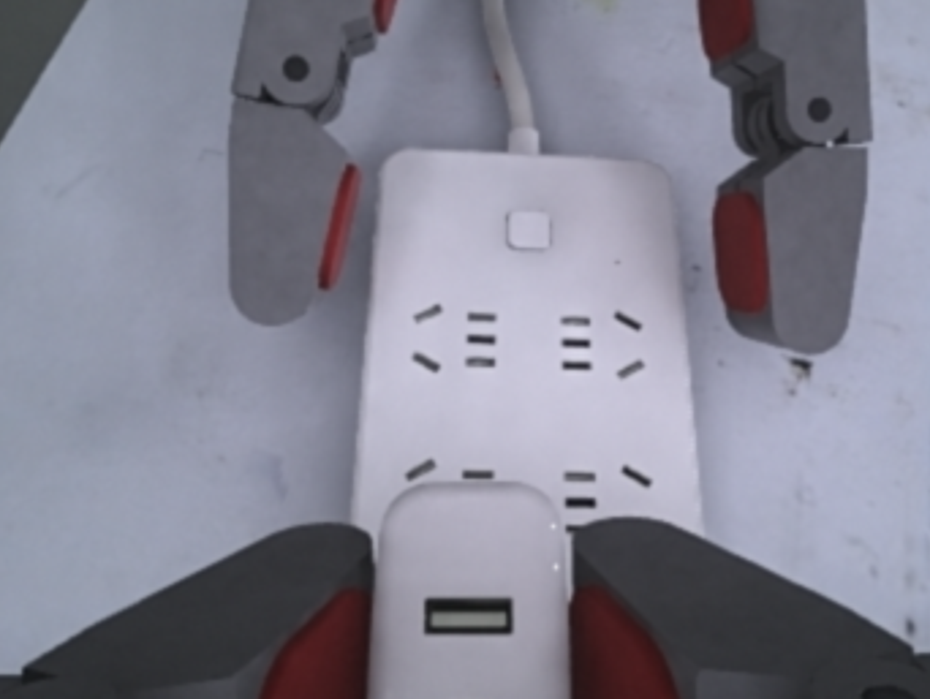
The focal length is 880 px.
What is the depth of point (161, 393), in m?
0.251
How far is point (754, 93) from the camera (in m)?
0.237
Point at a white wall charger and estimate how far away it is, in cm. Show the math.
Pixel: (433, 654)
Edges: (370, 643), (567, 643)
Apparent size = 567 - 370 = 197 px
Actual size ≈ 2.8 cm
Depth = focal length * actual size / apparent size = 880 * 2.8 / 197 = 12.5 cm
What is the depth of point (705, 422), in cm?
25.8
